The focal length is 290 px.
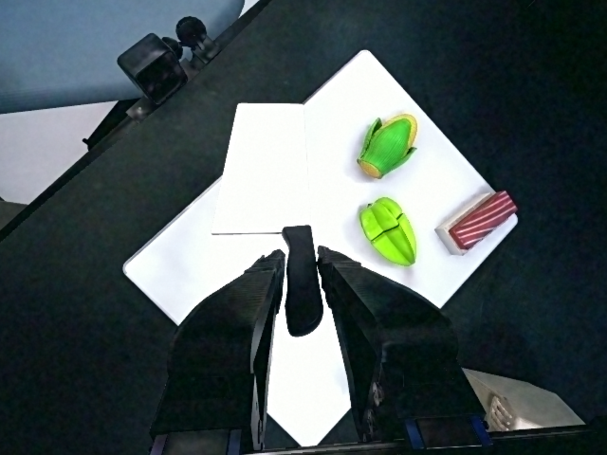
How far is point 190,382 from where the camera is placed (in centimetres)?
6.9

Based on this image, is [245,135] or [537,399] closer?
[245,135]

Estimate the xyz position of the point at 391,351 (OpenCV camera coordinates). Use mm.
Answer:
(21, 30, 71)

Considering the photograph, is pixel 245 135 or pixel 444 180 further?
pixel 444 180

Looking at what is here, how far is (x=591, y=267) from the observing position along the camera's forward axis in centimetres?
36.6

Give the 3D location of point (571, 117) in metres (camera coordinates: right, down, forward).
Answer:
(0.345, -0.142, 0.371)

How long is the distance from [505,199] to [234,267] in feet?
0.98

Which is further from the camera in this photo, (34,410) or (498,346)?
(498,346)

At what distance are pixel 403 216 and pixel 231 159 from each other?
19.8 cm

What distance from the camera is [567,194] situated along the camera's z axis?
0.37m

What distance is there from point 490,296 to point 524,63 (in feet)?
0.97

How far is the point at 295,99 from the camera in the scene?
32.8 cm

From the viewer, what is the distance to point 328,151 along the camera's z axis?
0.32m

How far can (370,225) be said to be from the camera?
11.45 inches

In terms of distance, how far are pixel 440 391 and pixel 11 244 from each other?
0.39m

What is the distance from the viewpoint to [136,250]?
0.30 m

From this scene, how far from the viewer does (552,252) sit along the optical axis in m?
0.36

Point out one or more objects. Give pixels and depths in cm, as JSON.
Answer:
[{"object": "corn", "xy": [395, 146], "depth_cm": 28.9}, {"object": "toy cleaver", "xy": [267, 130], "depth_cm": 19.0}, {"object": "red striped block", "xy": [485, 222], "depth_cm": 30.8}, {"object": "toy star fruit", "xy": [395, 244], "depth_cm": 29.4}]
